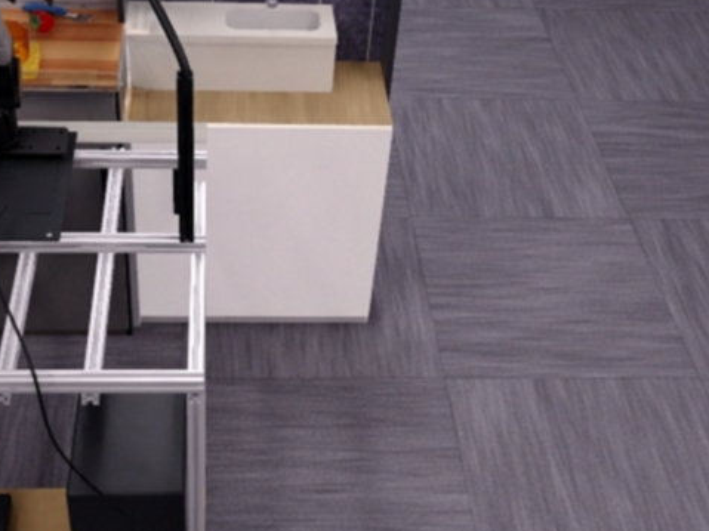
1. Compute the depth of the spot at pixel (x=138, y=175) in camera coordinates.
1.99m
2. Compute the depth of the spot at pixel (x=372, y=302) in camera coordinates.
2.35m
3. Compute the depth of the spot at pixel (x=240, y=212) in camera coordinates.
2.07m
4. Compute the depth of the spot at pixel (x=666, y=346) in camera coordinates.
2.33m
5. Compute the depth of the spot at pixel (x=71, y=31) in camera coordinates.
1.91m
6. Compute the depth of the spot at pixel (x=419, y=459) in camera coordinates.
2.04m
